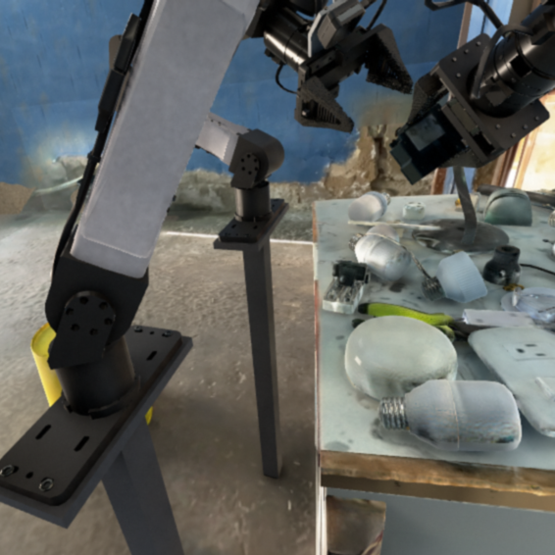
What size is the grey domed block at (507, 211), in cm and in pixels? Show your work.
Actual size: about 6.3 cm
Edge pixels: (507, 187), (507, 225)
Apparent size = 225 - 187 = 38 px
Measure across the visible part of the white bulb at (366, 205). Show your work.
Actual size: about 6.3 cm
Edge pixels: (349, 205), (387, 207)
Apparent size = sqrt((387 - 349)^2 + (207 - 205)^2) = 38 px
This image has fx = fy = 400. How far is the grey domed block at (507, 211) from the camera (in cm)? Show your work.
Distance from the camera = focal length * actual size / apparent size = 400 * 6.3 / 38 = 66.3 cm
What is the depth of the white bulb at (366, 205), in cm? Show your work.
Distance from the camera = focal length * actual size / apparent size = 400 * 6.3 / 38 = 66.3 cm
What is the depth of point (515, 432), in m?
0.257
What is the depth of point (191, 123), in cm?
25.0
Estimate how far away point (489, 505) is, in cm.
27.0
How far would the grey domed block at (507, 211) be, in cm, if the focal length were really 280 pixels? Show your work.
Distance from the camera = focal length * actual size / apparent size = 280 * 6.3 / 38 = 46.4 cm
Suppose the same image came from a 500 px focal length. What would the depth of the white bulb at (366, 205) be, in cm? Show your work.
Distance from the camera = focal length * actual size / apparent size = 500 * 6.3 / 38 = 82.9 cm
